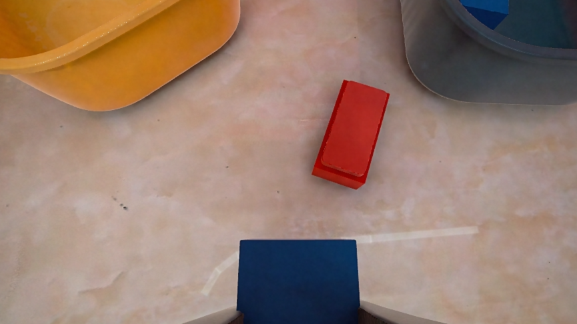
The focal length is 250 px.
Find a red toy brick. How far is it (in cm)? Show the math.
Position in the image: (357, 110)
Endpoints: (336, 183), (369, 86)
Apparent size = sqrt((369 - 336)^2 + (183 - 86)^2) = 102 px
Physical size ≈ 6.5 cm
Distance = focal length * physical size / apparent size = 250 * 6.5 / 102 = 15.9 cm
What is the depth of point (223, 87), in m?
0.183
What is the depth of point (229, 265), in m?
0.151
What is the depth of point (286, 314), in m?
0.063
